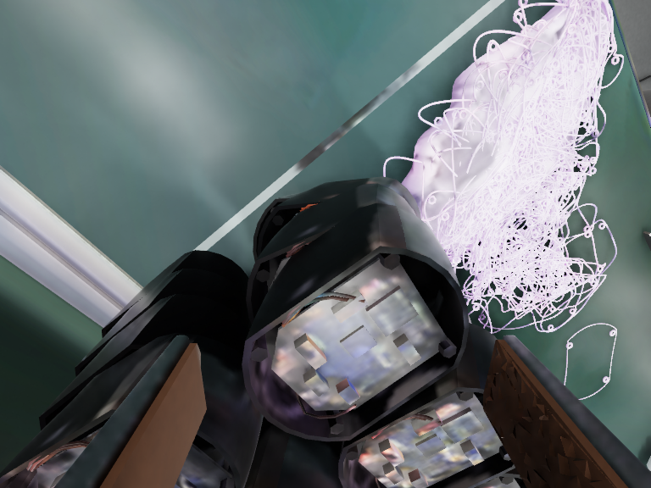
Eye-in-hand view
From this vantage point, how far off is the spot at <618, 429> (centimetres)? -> 37.8
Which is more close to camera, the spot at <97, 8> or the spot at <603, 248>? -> spot at <97, 8>
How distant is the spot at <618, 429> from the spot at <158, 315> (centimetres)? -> 49.3
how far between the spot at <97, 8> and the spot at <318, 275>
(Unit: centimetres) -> 19.1
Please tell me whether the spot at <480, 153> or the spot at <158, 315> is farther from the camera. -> spot at <480, 153>
